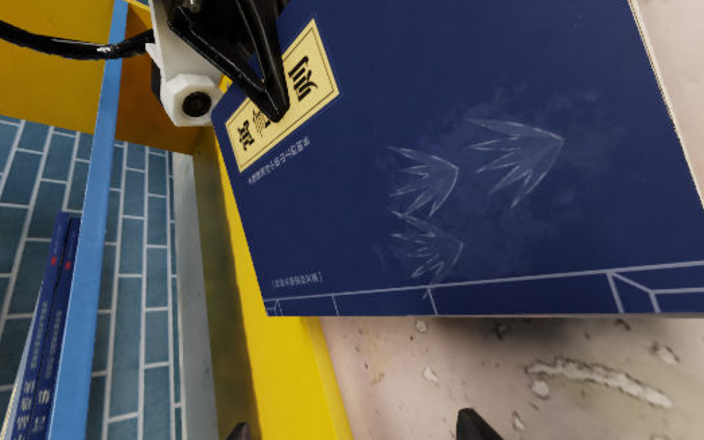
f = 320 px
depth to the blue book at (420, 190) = 0.105 m
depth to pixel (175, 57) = 0.194 m
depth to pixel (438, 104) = 0.095 m
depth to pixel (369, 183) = 0.119 m
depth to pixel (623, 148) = 0.070 m
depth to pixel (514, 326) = 0.137 m
